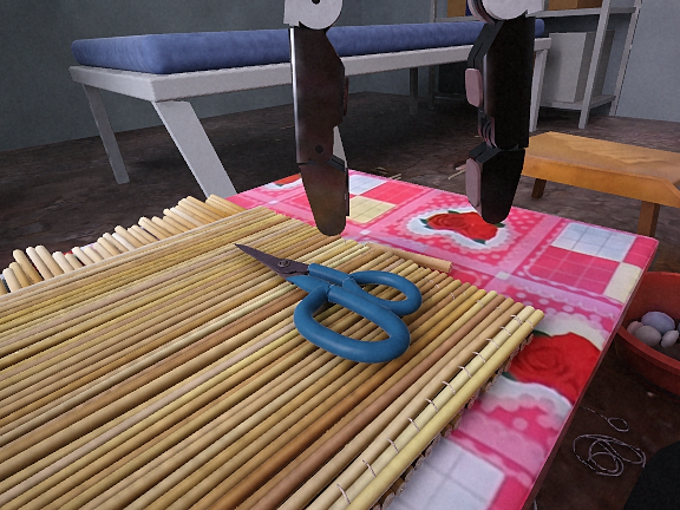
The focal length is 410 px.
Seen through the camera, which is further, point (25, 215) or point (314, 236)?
point (25, 215)

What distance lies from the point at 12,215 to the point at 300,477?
166.7cm

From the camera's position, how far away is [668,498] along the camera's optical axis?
21.5cm

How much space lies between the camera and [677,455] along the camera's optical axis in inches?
9.27

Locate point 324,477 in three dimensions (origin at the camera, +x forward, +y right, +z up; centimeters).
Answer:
(17.8, -0.6, -9.6)

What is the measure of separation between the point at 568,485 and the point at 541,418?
0.366 metres

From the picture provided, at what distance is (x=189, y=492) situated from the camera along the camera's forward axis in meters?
0.178

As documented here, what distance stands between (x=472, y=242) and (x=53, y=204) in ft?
5.243

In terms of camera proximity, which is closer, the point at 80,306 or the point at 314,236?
the point at 80,306

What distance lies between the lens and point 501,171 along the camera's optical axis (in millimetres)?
266

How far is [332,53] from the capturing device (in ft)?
0.771

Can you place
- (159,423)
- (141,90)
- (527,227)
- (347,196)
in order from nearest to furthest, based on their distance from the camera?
(159,423) < (347,196) < (527,227) < (141,90)

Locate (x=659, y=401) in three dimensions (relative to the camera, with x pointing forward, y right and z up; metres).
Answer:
(0.554, 0.462, -0.212)

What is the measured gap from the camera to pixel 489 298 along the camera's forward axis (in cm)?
27.9

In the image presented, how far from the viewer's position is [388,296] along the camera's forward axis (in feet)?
0.955

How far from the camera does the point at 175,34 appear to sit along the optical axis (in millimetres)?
934

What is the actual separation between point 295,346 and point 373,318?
5.1cm
